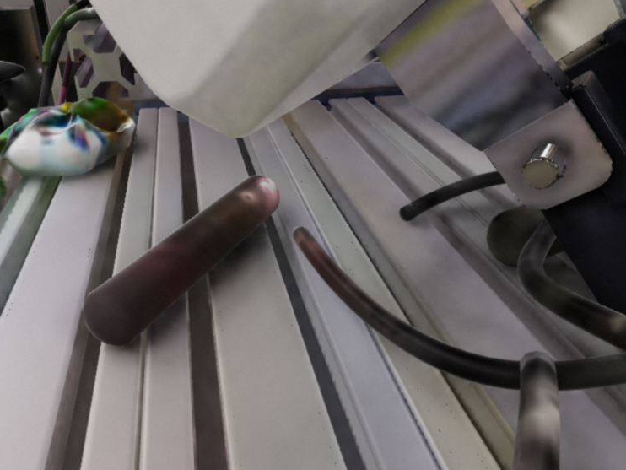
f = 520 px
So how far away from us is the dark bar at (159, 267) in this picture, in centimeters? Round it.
13
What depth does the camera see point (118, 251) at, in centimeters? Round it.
17
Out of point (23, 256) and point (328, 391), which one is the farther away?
point (23, 256)
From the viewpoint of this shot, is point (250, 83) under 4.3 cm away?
nope
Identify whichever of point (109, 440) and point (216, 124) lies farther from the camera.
point (109, 440)
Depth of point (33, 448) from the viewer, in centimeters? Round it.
10
